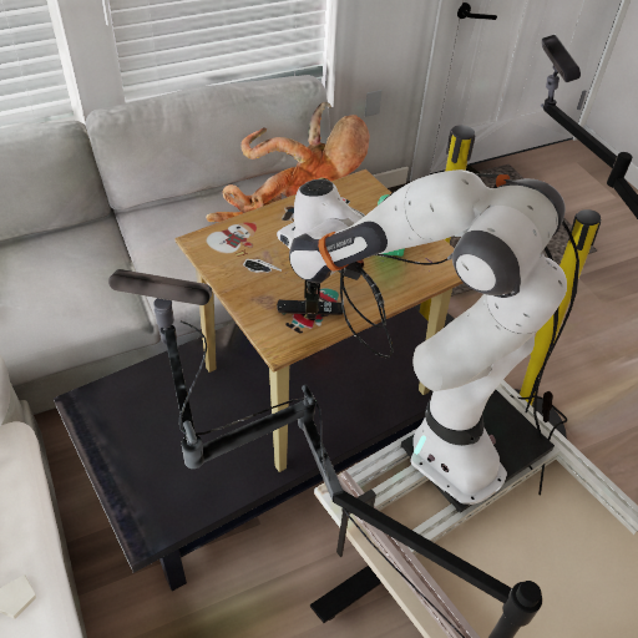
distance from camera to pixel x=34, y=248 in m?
Approximately 2.54 m.
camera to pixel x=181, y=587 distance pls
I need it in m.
Approximately 2.16 m.
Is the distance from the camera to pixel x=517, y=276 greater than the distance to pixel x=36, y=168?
No.
